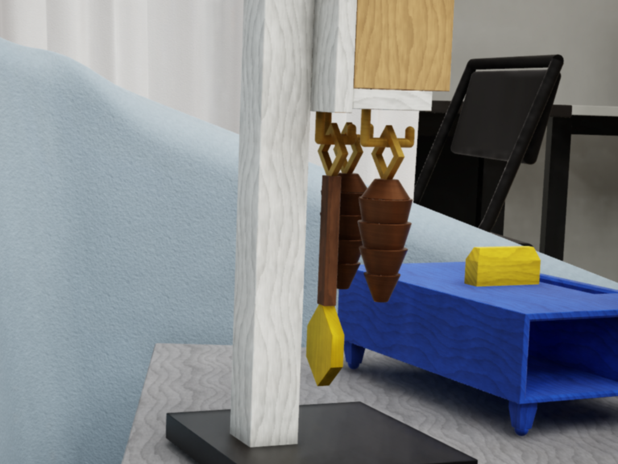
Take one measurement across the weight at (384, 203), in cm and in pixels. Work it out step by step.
True size ≈ 7.4 cm
Edge pixels: (382, 302), (387, 125)
Size in pixels = √((387 - 382)² + (302 - 125)²) = 177 px
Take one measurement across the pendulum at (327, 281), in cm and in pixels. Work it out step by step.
True size ≈ 11.3 cm
Edge pixels: (323, 385), (334, 123)
Size in pixels = √((334 - 323)² + (385 - 123)²) = 262 px
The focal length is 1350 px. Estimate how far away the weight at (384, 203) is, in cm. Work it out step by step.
Distance = focal length · true size / size in pixels = 1350 · 7.4 / 177 = 56.4 cm
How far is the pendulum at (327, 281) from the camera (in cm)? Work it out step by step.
Distance = focal length · true size / size in pixels = 1350 · 11.3 / 262 = 58.2 cm
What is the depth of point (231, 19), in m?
1.47
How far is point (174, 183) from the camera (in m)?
0.91
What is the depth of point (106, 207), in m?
0.91
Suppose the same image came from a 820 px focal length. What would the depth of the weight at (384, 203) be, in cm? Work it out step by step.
Distance = focal length · true size / size in pixels = 820 · 7.4 / 177 = 34.3 cm
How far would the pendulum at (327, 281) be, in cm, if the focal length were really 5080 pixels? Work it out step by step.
Distance = focal length · true size / size in pixels = 5080 · 11.3 / 262 = 219.1 cm
